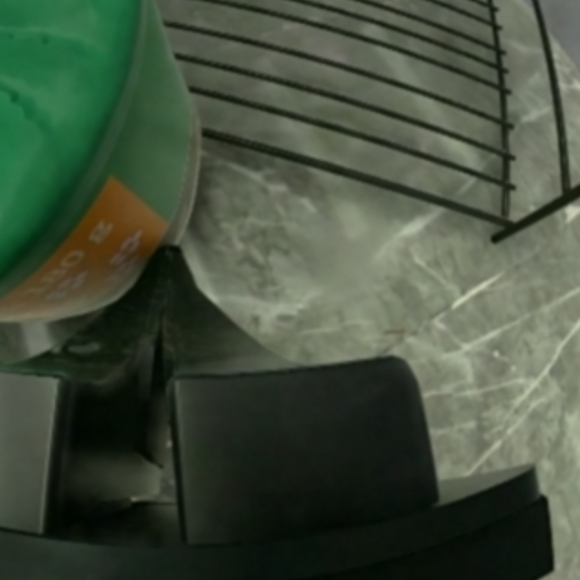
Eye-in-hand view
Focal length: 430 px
3D dist the spot at (11, 337) to the spot at (275, 30) - 19.1 centimeters.
distance from camera to the spot at (121, 370) - 5.5 centimeters.
how much farther the spot at (299, 63) is than the spot at (30, 94) - 13.6 centimeters.
distance between the spot at (121, 370) and the spot at (10, 350) - 12.6 centimeters.
the spot at (11, 337) distance from lens - 14.6 centimeters.
